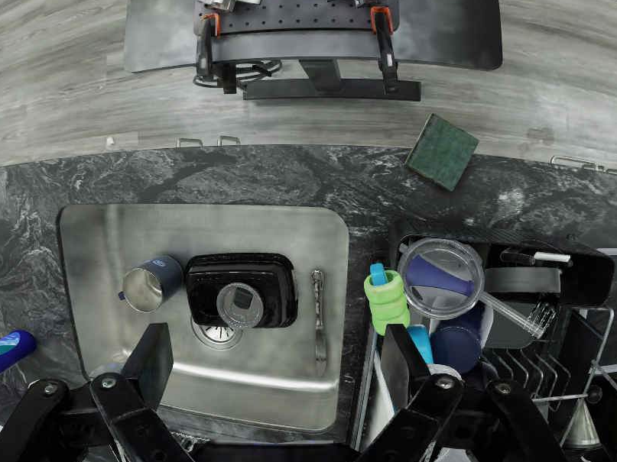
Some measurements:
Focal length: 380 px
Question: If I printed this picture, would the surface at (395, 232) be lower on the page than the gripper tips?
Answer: no

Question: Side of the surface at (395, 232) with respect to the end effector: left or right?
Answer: right

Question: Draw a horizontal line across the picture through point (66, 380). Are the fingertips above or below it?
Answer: above

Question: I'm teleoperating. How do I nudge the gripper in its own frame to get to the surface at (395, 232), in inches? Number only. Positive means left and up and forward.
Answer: (-5.1, -1.0, 9.8)

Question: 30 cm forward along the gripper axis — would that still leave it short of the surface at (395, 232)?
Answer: no

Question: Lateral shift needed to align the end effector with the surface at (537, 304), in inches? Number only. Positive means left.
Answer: -10.4

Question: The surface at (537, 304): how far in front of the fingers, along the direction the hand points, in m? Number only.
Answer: 0.149

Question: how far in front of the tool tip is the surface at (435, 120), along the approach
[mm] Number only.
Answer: 334

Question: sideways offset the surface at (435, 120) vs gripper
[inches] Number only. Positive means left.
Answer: -8.0

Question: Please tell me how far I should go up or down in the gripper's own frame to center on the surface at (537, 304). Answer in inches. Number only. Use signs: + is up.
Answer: -2.7

